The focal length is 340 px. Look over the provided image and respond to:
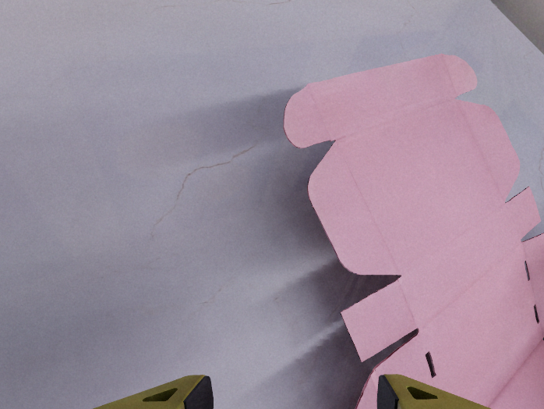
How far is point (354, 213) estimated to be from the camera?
21.9cm

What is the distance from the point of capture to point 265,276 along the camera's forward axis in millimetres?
273

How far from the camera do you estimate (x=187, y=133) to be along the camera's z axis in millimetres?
331

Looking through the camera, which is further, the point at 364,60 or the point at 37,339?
the point at 364,60

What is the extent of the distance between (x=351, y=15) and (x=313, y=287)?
426 millimetres

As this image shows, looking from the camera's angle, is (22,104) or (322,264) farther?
(22,104)

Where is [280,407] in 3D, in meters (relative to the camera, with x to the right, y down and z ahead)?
(0.007, 0.138, 0.226)

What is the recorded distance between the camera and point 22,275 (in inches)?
9.57

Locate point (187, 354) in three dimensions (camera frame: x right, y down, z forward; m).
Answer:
(-0.055, 0.102, 0.234)

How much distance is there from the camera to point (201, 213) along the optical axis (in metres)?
0.291

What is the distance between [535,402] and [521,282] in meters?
0.100

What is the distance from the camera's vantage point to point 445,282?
0.233 meters

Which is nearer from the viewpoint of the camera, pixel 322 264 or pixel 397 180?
pixel 397 180

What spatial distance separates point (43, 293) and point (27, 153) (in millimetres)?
115

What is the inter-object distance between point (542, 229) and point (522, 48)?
41.9 cm

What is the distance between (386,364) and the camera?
20.4cm

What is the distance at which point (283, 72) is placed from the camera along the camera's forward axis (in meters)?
0.406
